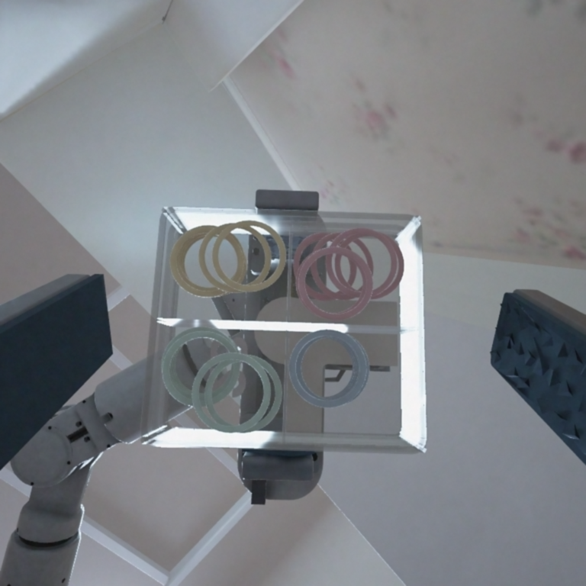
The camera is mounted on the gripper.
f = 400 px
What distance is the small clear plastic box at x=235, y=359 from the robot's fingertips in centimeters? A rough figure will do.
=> ~2 centimeters
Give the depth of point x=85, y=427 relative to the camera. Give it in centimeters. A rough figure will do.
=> ~43 centimeters
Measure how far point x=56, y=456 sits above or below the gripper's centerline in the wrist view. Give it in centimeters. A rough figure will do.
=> Down by 25 centimeters
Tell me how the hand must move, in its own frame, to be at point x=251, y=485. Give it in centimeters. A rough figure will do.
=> Left by 2 centimeters; down by 12 centimeters; forward by 8 centimeters
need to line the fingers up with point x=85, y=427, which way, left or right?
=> Left
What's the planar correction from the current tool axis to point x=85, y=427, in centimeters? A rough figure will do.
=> Left by 22 centimeters; down by 23 centimeters
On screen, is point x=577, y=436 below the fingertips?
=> Yes
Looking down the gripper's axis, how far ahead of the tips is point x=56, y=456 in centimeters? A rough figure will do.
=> ~25 centimeters
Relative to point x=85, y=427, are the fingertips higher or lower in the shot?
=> Higher
